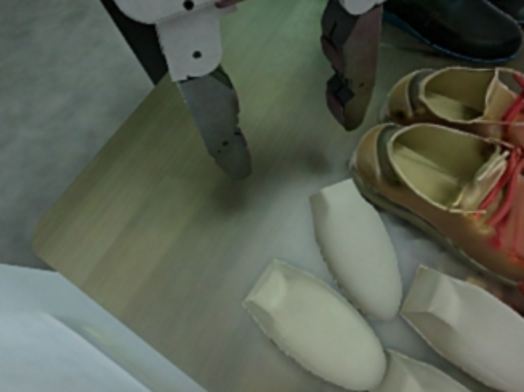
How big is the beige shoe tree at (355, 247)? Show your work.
Real size ≈ 14.4 cm
Endpoints: (328, 185), (388, 319)
Apparent size = sqrt((388 - 328)^2 + (319 - 185)^2) = 147 px
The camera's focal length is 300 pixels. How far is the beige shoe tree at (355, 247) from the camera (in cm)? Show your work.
Distance = focal length * real size / apparent size = 300 * 14.4 / 147 = 29.4 cm
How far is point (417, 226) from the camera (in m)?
0.35
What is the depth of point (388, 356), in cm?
28.6
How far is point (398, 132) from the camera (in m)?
0.32
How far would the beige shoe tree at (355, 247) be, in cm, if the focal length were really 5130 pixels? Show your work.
Distance = focal length * real size / apparent size = 5130 * 14.4 / 147 = 502.5 cm
